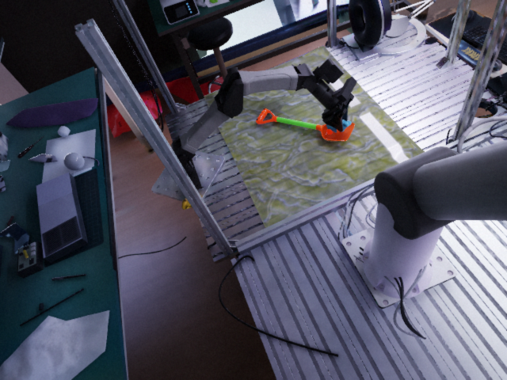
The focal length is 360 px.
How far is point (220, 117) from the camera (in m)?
1.18
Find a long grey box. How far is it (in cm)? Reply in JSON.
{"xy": [66, 226], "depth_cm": 134.2}
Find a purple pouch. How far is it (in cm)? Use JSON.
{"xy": [28, 118], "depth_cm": 183.4}
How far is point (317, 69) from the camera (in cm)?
118.3
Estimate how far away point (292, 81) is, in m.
1.14
